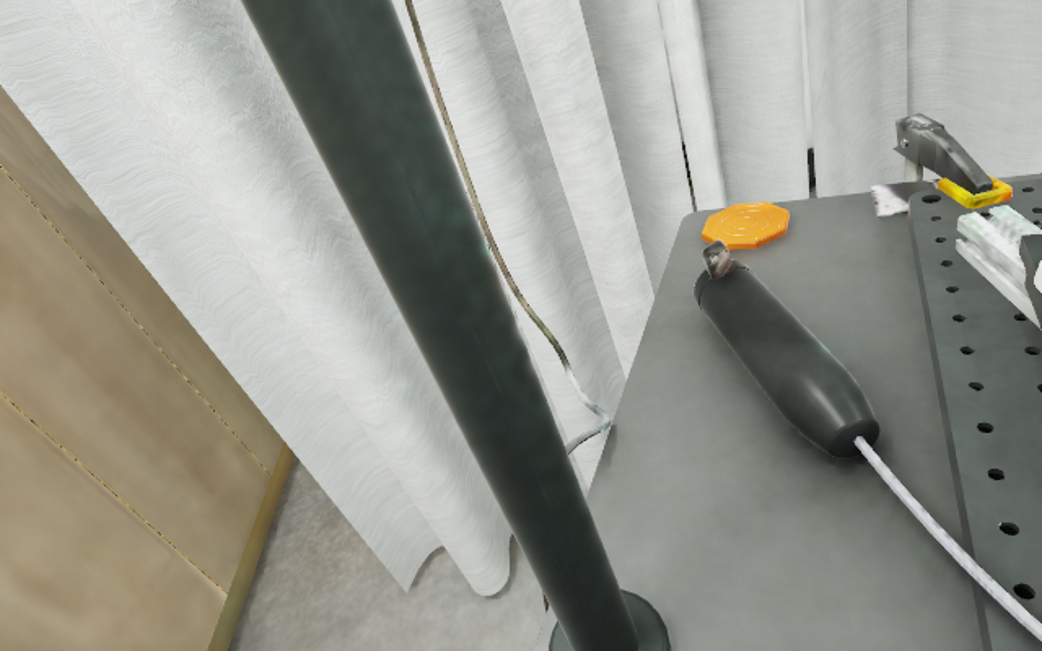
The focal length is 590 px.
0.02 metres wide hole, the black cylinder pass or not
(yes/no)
no
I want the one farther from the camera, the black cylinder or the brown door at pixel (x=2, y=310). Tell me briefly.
That would be the brown door.
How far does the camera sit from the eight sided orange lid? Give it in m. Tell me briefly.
It's about 0.477 metres away.
